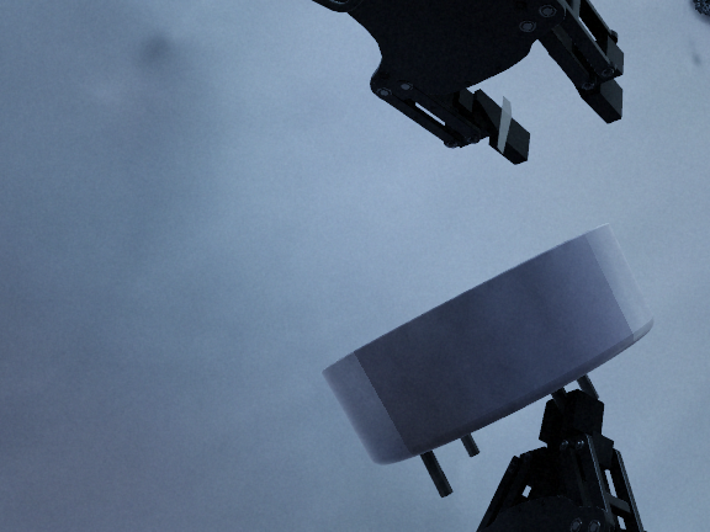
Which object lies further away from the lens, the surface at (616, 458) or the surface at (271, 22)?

The surface at (271, 22).

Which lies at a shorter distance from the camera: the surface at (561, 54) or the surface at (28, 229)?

The surface at (561, 54).

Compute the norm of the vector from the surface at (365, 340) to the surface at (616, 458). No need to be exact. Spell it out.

Twenty-two centimetres.

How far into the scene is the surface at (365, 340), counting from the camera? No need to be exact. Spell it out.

Fifty-three centimetres.

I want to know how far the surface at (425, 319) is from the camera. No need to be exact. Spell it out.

Thirty-four centimetres.

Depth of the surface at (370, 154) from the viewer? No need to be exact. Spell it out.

Fifty-seven centimetres.

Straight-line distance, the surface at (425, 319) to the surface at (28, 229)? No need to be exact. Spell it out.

Twenty-one centimetres.

